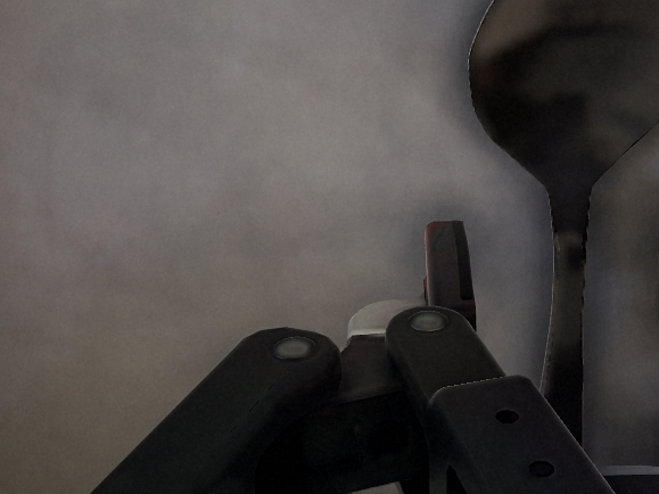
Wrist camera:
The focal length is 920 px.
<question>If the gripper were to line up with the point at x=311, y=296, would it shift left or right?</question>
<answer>left</answer>
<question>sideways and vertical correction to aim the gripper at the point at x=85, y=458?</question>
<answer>left by 0.104 m, down by 0.060 m</answer>
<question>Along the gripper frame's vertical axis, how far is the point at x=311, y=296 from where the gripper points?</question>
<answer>down by 0.012 m</answer>
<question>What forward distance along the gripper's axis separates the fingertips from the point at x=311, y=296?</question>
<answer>0.013 m</answer>
